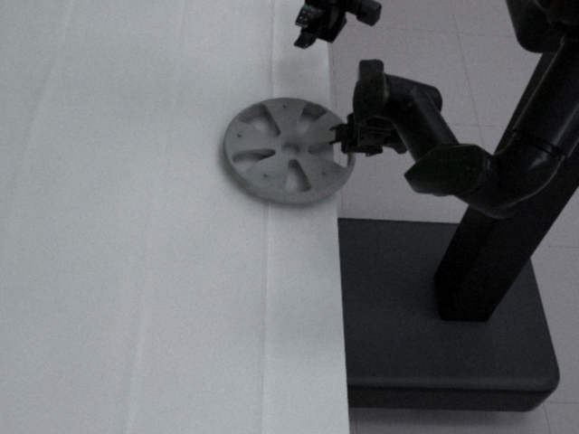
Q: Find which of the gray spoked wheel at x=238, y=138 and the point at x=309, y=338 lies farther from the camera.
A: the gray spoked wheel at x=238, y=138
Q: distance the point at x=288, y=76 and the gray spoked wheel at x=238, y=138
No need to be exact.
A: roughly 0.3 m
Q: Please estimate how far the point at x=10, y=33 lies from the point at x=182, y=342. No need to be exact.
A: roughly 1.0 m
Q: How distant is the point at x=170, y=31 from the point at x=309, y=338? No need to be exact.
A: roughly 0.9 m
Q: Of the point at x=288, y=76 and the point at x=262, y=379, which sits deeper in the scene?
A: the point at x=288, y=76
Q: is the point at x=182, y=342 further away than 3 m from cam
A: nope
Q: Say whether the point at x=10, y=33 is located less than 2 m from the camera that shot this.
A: yep
